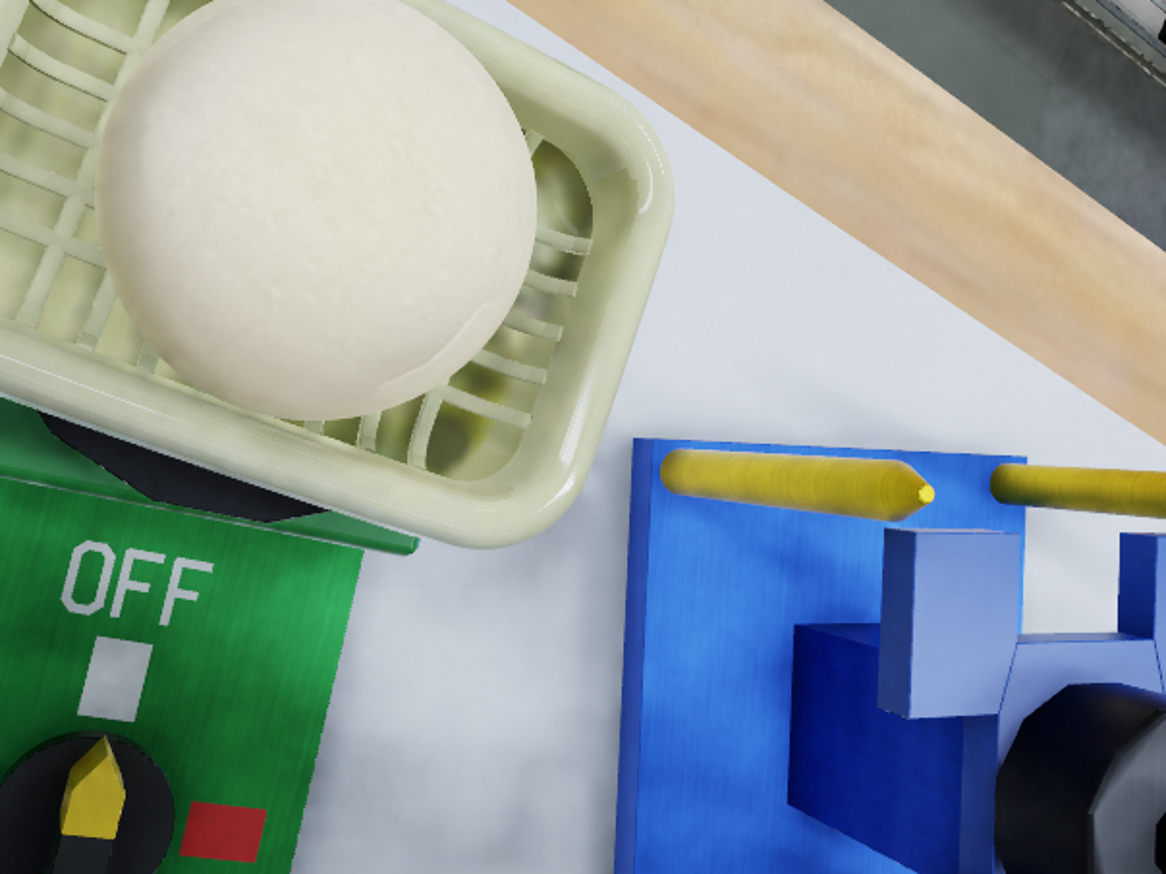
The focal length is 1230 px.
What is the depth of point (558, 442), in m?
0.214
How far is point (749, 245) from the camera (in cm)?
39.7
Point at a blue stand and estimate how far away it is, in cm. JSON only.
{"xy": [757, 616], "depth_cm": 38.0}
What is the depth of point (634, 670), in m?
0.370
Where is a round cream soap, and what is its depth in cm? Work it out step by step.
Position in the image: (352, 128)
Edges: (189, 15), (436, 385)
Span in pixels = √((436 - 189)² + (385 - 15)²) = 445 px
Physical span ≈ 6.3 cm
Distance = focal length × physical span / span in pixels = 1230 × 6.3 / 445 = 17.4 cm
